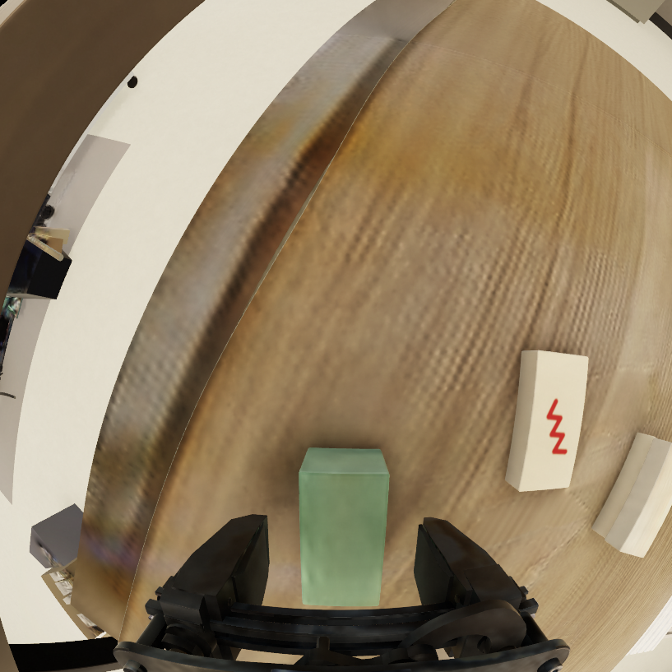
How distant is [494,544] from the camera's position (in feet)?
0.417

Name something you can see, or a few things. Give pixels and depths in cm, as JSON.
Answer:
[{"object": "wooden rectangle", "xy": [536, 452], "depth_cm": 11.4}, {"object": "rectangular block", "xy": [632, 535], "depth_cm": 9.5}]

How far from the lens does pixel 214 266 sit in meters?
0.141

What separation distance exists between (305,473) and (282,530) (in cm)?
5.2

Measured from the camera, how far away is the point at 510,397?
0.431 ft

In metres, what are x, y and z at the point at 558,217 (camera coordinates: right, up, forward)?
(0.112, 0.061, 0.135)

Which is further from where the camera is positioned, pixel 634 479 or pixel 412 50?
pixel 412 50

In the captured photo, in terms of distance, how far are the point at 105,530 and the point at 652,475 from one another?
0.297 meters

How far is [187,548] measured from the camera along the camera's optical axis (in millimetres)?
131

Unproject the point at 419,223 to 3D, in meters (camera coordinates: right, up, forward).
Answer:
(0.036, 0.050, 0.137)

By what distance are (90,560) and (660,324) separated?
1.247ft

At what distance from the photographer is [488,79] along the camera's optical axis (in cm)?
14.1

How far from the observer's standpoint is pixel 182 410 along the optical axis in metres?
0.138

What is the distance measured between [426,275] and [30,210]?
0.134m

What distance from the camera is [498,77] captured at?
5.56 inches

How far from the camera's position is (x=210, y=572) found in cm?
6.5
